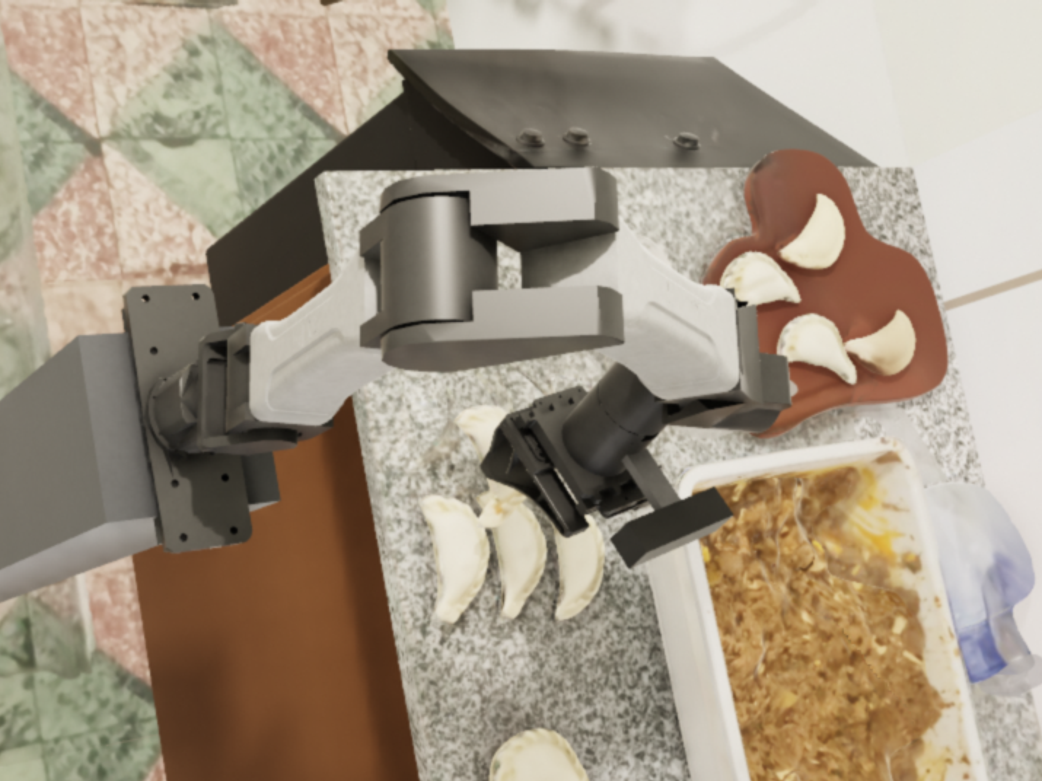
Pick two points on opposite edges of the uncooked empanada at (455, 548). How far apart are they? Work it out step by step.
Physical size ~ 9.3 cm
Endpoints: (451, 497), (462, 611)
Apparent size = sqrt((462 - 451)**2 + (611 - 497)**2) = 115 px
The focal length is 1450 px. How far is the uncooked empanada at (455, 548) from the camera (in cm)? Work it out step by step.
Distance = focal length * physical size / apparent size = 1450 * 9.3 / 115 = 117.3 cm
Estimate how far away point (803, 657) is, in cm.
130.4
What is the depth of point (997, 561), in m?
1.446
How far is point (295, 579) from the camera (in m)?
1.454
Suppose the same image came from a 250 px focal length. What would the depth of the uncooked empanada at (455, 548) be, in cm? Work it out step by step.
Distance = focal length * physical size / apparent size = 250 * 9.3 / 115 = 20.2 cm
